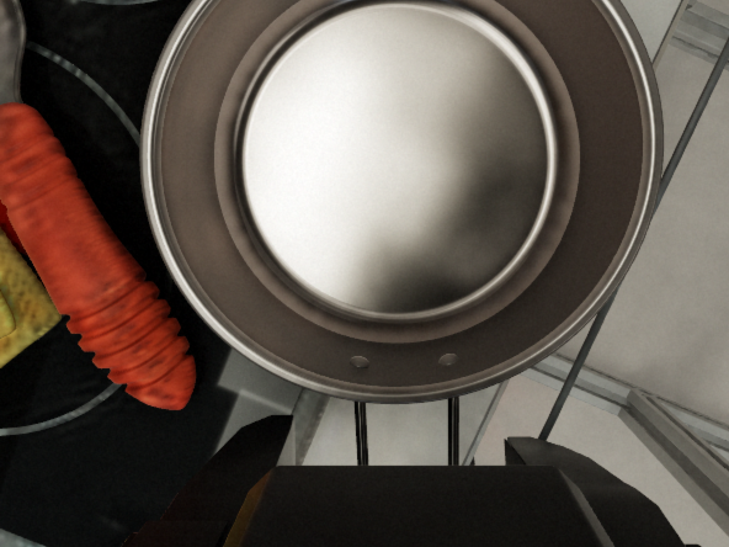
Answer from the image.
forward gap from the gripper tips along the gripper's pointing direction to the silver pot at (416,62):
2.4 cm
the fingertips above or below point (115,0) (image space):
below
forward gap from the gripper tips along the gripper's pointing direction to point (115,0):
2.9 cm
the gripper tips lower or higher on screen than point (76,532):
higher
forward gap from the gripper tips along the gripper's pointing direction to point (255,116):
2.3 cm
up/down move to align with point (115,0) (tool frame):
up by 10.4 cm
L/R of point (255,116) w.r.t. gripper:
left
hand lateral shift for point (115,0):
left by 7.0 cm
